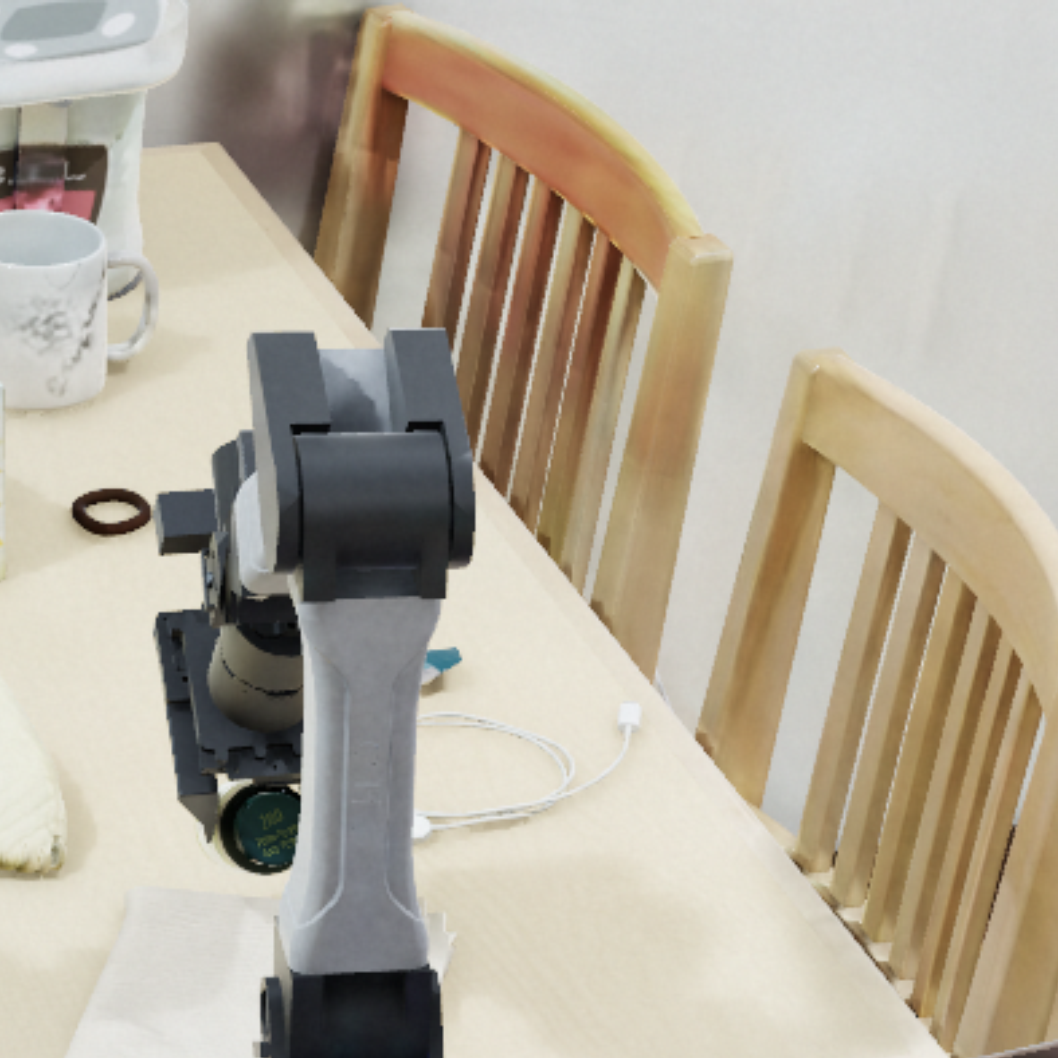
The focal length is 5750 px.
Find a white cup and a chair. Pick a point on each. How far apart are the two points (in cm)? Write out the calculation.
White cup: pixel (57, 310), depth ≈ 362.3 cm
Chair: pixel (616, 210), depth ≈ 386.8 cm
Offset in the image plane ≈ 34.4 cm
Depth offset = 386.8 - 362.3 = 24.5 cm
Distance = sqrt(offset in the image plane^2 + depth offset^2) = sqrt(34.4^2 + 24.5^2) = 42.2 cm
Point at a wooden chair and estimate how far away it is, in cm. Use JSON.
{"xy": [994, 678], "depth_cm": 343.7}
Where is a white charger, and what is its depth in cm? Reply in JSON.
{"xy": [624, 726], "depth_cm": 335.3}
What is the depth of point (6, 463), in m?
3.59
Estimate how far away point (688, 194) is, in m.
4.26
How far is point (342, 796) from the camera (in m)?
2.65
